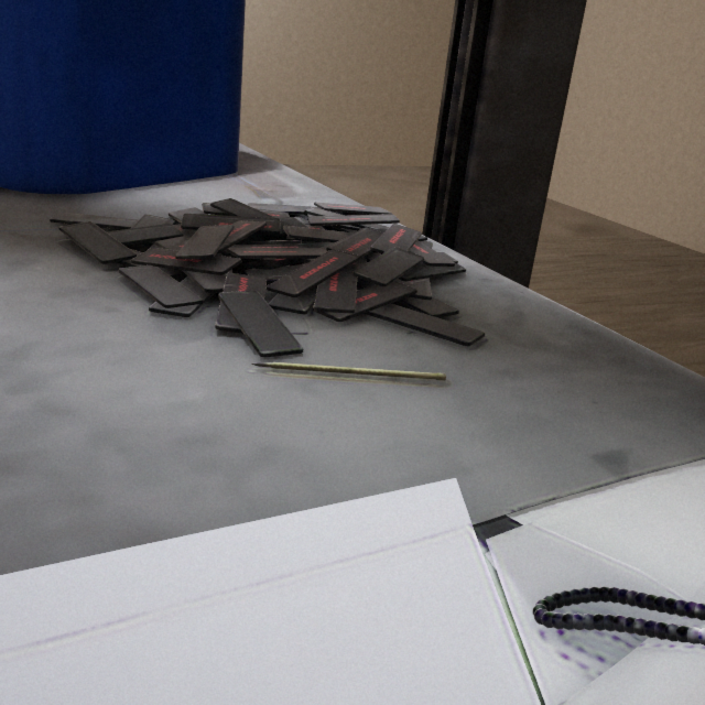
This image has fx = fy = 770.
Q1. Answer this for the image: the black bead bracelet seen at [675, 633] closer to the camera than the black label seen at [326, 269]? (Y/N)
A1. Y

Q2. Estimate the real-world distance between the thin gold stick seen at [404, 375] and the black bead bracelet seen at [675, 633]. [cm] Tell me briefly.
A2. roughly 18.8 centimetres

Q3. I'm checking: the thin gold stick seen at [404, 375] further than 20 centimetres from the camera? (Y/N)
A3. Y

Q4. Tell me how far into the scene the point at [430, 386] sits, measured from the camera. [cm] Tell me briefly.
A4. 36.7 centimetres, roughly.

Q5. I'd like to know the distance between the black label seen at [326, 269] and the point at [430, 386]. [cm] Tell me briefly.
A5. About 13.8 centimetres apart.

